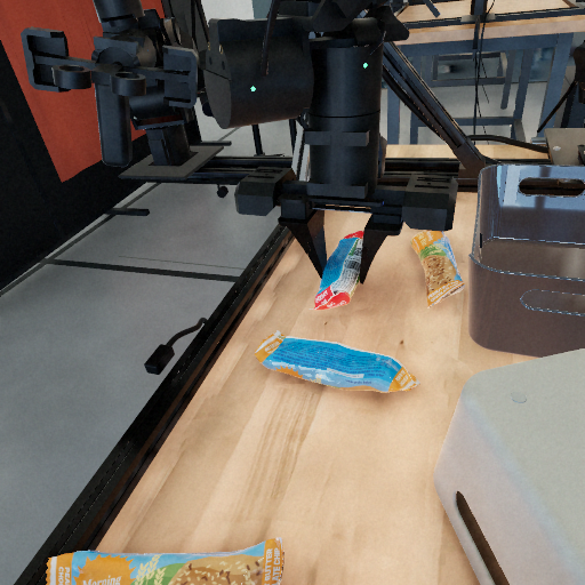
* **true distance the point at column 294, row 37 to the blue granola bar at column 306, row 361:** 22.9 centimetres
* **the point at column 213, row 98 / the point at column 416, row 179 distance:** 17.4 centimetres
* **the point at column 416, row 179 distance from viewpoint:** 37.8 centimetres
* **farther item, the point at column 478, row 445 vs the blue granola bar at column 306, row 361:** the blue granola bar at column 306, row 361
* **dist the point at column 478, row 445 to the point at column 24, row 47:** 58.5 centimetres
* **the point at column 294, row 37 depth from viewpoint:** 30.7 centimetres
